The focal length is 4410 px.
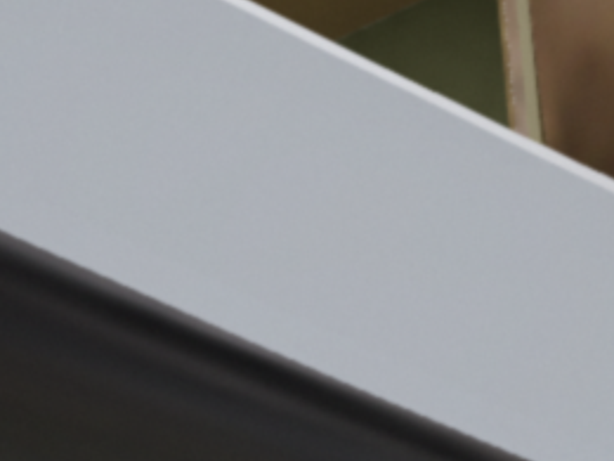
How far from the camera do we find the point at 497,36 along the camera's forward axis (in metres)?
1.017

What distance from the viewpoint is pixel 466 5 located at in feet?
3.363

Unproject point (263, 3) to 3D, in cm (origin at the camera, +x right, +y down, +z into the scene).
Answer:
(-1.0, -5.4, 104.5)

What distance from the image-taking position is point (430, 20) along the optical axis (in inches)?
40.57

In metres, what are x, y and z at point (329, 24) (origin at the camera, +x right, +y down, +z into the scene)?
(0.005, -0.049, 1.058)

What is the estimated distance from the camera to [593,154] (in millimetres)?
800

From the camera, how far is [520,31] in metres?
0.816

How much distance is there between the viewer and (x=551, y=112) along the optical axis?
0.808 meters

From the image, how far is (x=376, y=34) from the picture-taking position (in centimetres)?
103.9

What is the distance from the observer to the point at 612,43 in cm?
80.4

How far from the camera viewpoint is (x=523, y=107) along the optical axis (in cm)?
81.0

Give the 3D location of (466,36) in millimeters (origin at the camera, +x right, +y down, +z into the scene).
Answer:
(37, -45, 1022)
